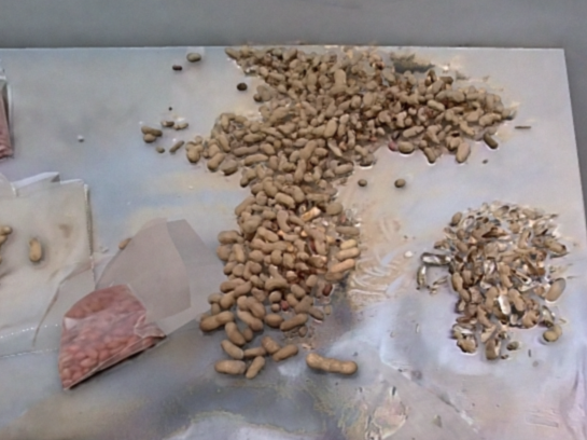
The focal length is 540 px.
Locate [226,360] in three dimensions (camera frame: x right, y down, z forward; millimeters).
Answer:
(-76, 174, 672)

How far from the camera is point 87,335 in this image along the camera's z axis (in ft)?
2.385

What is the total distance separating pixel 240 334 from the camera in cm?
69.6

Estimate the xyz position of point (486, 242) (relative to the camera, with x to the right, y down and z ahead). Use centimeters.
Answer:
(26.2, 2.8, 70.1)

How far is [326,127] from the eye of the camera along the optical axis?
35.53 inches

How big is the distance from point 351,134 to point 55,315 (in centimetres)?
49.8

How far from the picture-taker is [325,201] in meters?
0.839

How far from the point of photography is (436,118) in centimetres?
89.7

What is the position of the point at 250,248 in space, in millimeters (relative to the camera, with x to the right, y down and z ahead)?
(-52, 46, 800)

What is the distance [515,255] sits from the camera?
2.190 feet

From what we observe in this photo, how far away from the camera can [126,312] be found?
0.745 metres

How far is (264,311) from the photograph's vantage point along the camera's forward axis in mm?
709

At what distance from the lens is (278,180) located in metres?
0.868
